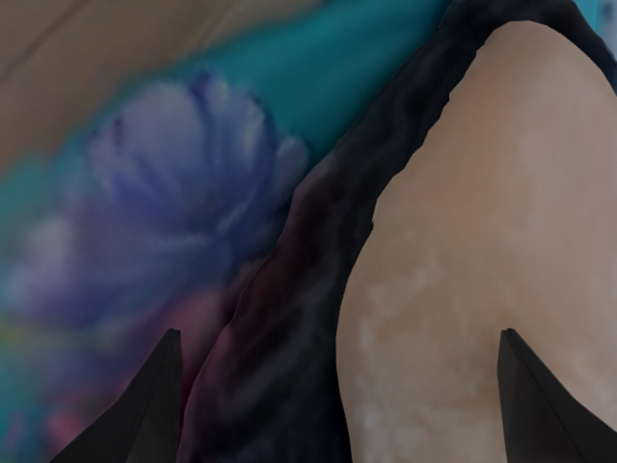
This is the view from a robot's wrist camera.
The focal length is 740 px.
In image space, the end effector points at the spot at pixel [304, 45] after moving up.
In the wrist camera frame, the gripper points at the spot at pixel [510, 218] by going up.
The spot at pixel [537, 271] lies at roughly 0.20 m from the camera.
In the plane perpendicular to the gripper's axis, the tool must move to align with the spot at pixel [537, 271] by 0.05 m right and 0.00 m up.
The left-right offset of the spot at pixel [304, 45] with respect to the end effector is 0.01 m left.
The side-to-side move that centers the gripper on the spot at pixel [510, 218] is 0.05 m right.
